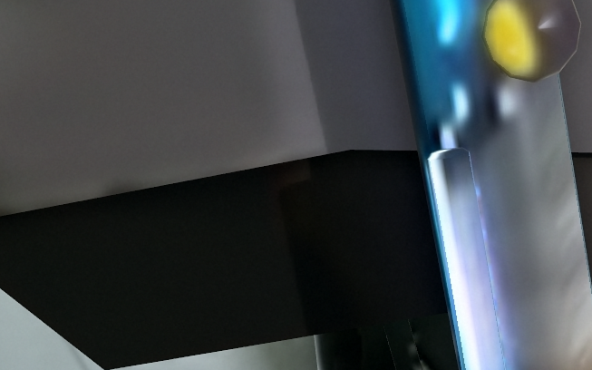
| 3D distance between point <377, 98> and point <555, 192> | 32 mm |
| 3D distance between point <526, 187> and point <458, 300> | 18 mm |
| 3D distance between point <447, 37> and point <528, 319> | 40 mm |
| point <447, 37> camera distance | 136 mm |
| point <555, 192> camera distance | 139 mm |
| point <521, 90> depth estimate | 136 mm |
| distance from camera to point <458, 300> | 139 mm |
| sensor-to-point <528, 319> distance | 140 mm |
